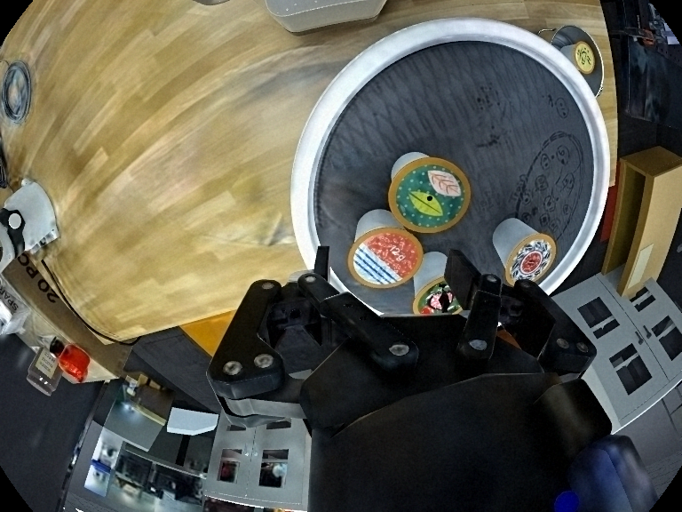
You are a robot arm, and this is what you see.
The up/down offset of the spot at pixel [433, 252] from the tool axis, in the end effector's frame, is 20 mm down.
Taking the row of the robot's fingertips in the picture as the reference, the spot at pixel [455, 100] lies above it.
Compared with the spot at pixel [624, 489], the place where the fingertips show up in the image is higher.
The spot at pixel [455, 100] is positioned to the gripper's right.
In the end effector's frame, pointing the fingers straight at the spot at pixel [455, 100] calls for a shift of 49 mm right and 105 mm up.
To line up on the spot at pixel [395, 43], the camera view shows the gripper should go up.
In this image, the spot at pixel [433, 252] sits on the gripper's right.
